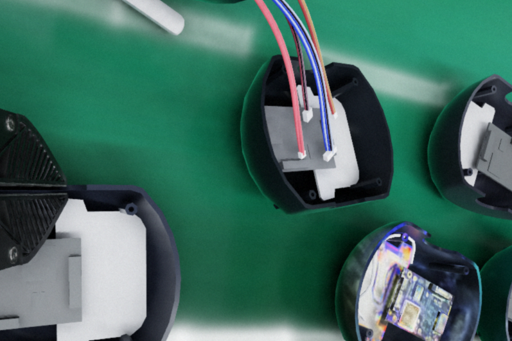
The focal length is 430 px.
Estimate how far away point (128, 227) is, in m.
0.214
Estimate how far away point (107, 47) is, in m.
0.254
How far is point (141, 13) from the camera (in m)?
0.250
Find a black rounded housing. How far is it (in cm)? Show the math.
Location: (469, 171)
Edge pixels: (483, 78), (483, 214)
Apparent size = 214 − 78 = 136 px
Actual size ≈ 10.4 cm
Distance = focal length × actual size ÷ apparent size = 430 × 10.4 ÷ 136 = 32.9 cm
